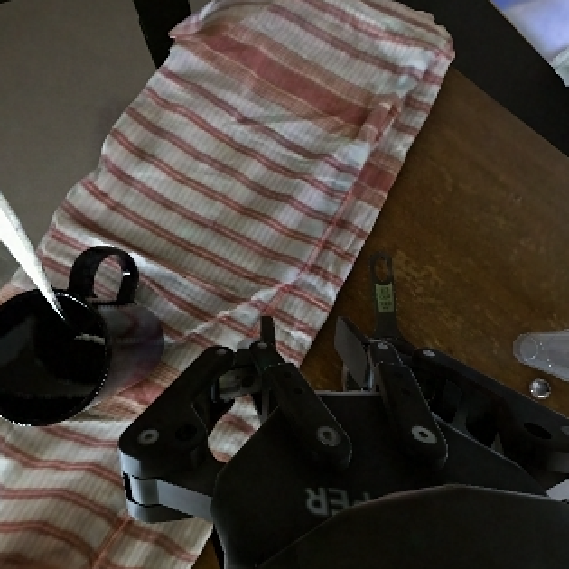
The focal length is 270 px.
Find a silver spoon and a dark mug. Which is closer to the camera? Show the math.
Silver spoon: pixel (11, 228), depth ≈ 13.1 cm
Dark mug: pixel (27, 349), depth ≈ 19.7 cm
Compare the depths: 13.1 < 19.7
Closer: silver spoon
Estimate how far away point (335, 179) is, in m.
0.282
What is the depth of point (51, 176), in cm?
105.6
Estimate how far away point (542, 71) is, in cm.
117.4
